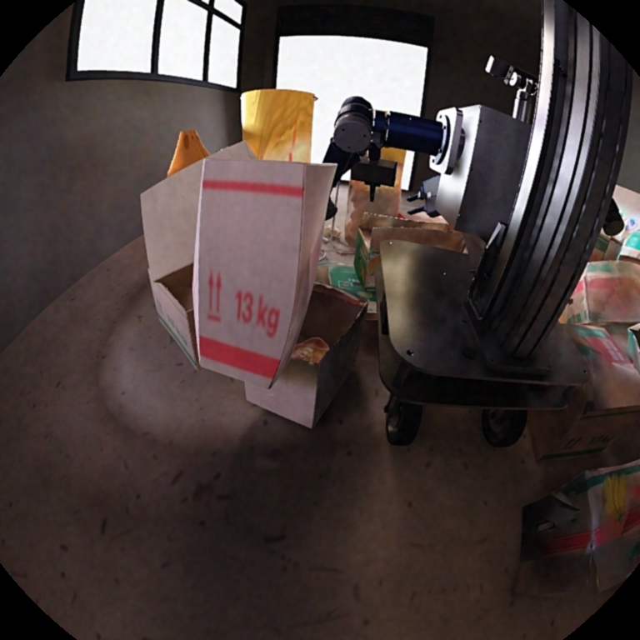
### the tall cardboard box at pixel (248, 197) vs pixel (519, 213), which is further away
pixel (519, 213)

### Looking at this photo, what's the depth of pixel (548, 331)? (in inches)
approximately 14.8 inches

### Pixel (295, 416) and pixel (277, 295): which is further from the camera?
pixel (295, 416)

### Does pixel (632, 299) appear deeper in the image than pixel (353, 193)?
no

